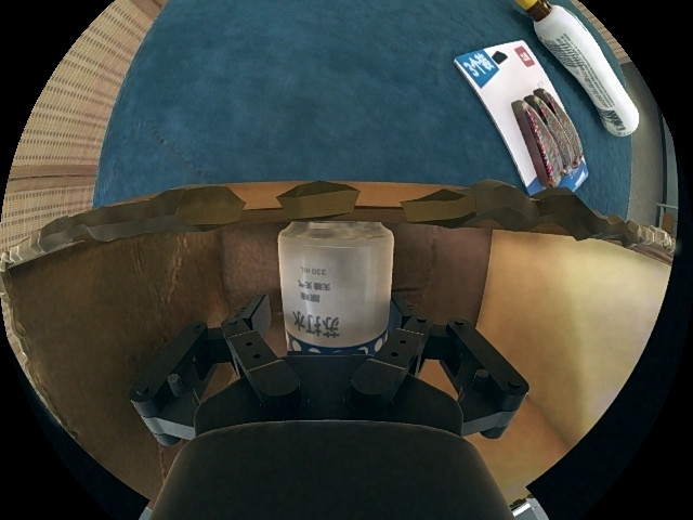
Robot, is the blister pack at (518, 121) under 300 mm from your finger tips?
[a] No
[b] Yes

b

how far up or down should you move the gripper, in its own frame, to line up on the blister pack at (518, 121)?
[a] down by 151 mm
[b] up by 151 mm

b

